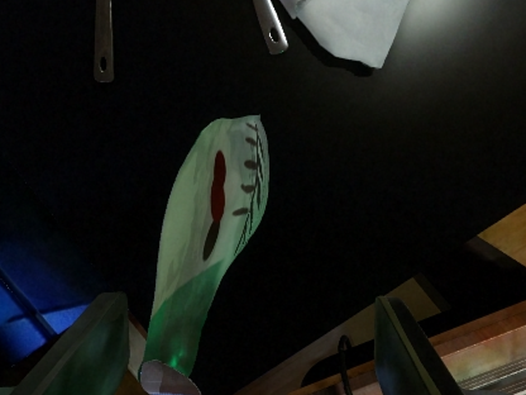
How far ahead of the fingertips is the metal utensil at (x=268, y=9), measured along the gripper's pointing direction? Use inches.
9.8 inches
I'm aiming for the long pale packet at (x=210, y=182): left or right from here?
Left
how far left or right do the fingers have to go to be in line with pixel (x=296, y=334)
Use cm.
Right 2.9 centimetres
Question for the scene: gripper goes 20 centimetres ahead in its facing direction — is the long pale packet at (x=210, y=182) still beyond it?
No
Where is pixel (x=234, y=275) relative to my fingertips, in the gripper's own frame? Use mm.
Left 35 millimetres / down 115 millimetres / forward 255 millimetres
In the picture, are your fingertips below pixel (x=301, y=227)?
Yes
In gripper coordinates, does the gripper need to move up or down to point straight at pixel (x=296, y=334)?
Down
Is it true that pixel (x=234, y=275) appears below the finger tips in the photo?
No
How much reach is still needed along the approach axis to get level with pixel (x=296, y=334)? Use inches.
10.1 inches
